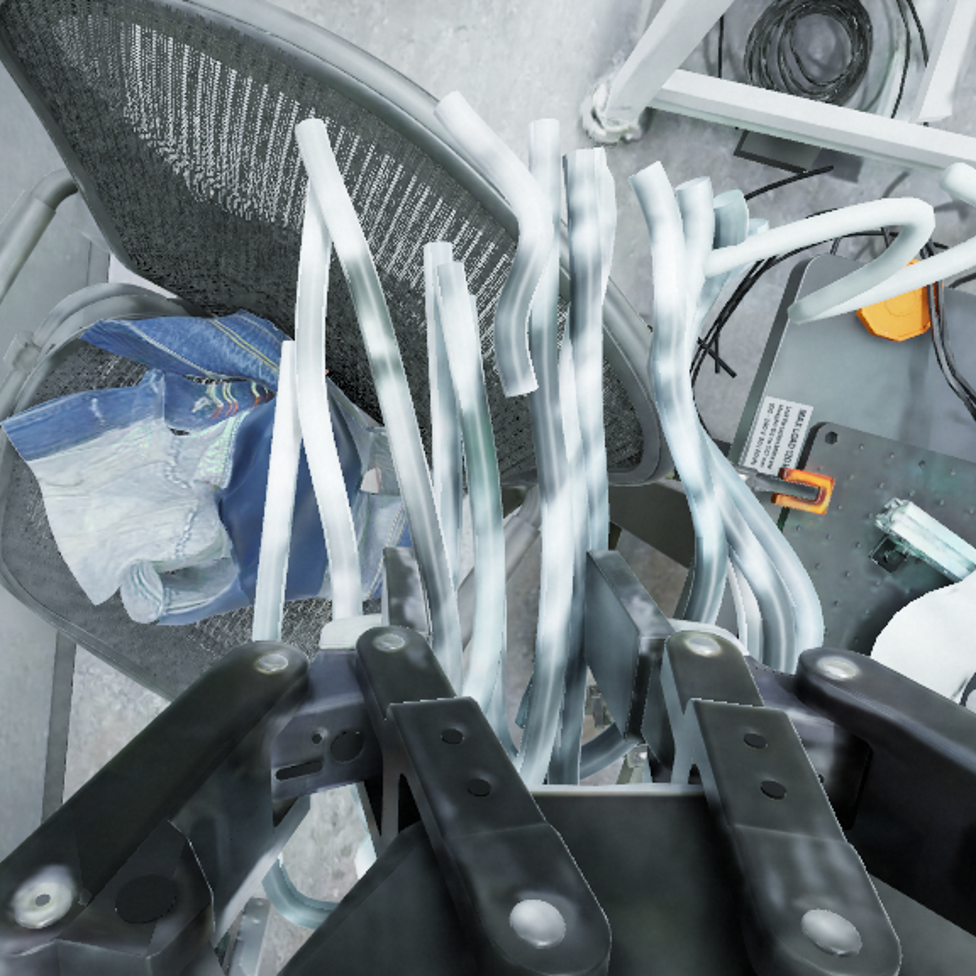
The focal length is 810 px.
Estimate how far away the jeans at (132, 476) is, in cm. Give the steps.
Actual size ~ 28.8 cm
Edge pixels: (117, 587), (155, 318)
Apparent size = sqrt((155 - 117)**2 + (587 - 318)**2) = 272 px
Distance = focal length * actual size / apparent size = 810 * 28.8 / 272 = 85.8 cm
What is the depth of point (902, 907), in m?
0.083
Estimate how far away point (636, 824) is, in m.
0.093
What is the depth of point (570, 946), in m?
0.069
